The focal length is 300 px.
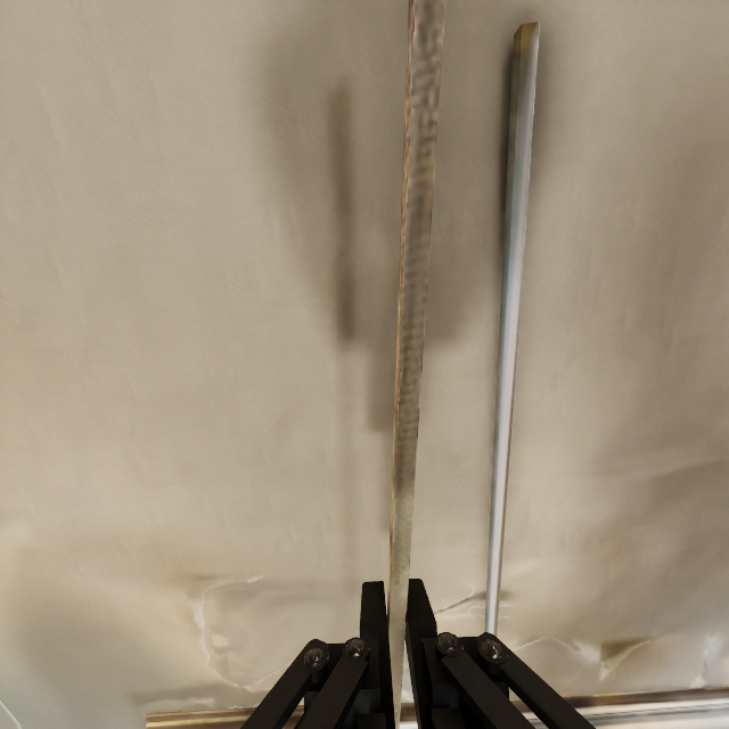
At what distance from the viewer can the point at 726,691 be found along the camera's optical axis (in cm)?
17.6

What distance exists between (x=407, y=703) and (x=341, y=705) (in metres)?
0.184

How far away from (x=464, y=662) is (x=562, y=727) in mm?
19

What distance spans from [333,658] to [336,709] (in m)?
0.016

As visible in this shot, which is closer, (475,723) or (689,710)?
(475,723)

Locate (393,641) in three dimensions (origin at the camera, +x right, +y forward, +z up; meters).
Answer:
(0.009, 0.092, -0.085)

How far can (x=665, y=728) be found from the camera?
0.176 metres

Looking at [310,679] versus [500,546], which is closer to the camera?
[310,679]

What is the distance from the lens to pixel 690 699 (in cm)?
17.5

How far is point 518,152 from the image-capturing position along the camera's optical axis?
9.1 centimetres

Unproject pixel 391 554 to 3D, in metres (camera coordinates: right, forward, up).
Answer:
(0.007, 0.082, -0.051)

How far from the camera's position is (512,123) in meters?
0.091

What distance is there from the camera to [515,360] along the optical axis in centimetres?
11.2

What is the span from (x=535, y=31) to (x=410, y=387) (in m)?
0.104

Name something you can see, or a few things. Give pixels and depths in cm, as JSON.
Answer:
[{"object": "thin beige strip", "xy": [407, 406], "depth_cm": 6.7}]

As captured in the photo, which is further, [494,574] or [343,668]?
[494,574]

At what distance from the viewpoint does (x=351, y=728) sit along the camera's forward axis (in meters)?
0.068

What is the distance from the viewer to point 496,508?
13.3 cm
